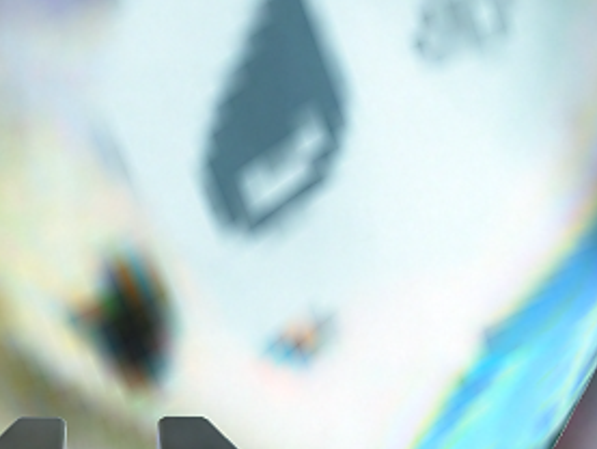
* **distance from camera to the surface at 87,279:** 128mm.
* **the surface at 87,214 depth (from camera):** 128mm.
* **depth at the surface at 384,78:** 130mm.
* **range to the surface at 106,128:** 127mm.
* **sensor-to-surface at 335,139 distance:** 130mm.
* **distance camera to the surface at 317,359:** 133mm.
* **depth at the surface at 123,342:** 128mm.
